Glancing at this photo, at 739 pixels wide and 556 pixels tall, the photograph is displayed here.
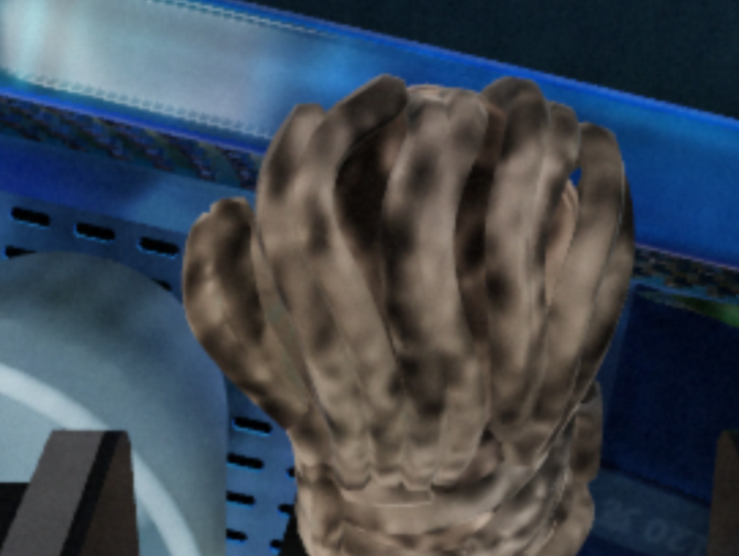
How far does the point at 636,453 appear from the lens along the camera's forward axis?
8.57 inches

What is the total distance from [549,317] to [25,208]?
0.158m

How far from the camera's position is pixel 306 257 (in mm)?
150

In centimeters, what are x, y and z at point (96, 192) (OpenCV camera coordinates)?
(-5.0, -1.6, 28.6)

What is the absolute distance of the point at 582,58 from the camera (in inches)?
11.13

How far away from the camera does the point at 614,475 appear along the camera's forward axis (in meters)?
0.216

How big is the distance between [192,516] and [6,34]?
63 millimetres

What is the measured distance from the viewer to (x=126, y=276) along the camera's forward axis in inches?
10.89

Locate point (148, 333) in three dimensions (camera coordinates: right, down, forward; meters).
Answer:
(-0.035, 0.009, 0.246)

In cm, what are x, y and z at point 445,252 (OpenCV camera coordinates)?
(0.7, -0.2, 14.6)

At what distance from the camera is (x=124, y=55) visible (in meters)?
0.181

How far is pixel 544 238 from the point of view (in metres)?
0.149

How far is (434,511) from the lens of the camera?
7.10 inches

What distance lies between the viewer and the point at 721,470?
149 millimetres
